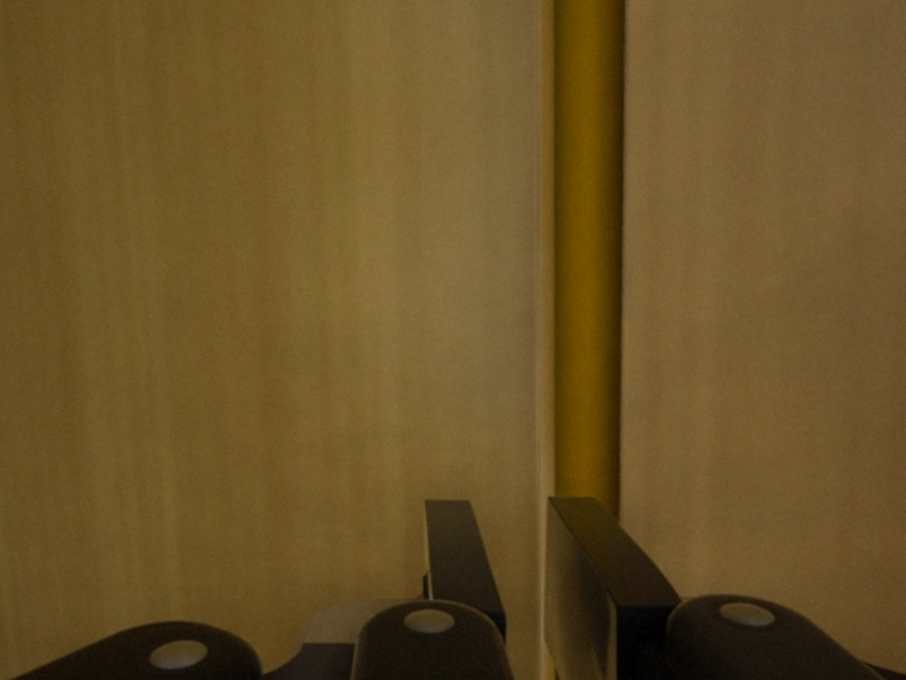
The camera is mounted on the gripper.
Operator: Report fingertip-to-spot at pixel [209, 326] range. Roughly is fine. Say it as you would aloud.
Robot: ten centimetres
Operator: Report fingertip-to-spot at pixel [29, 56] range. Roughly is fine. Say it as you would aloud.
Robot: eighteen centimetres
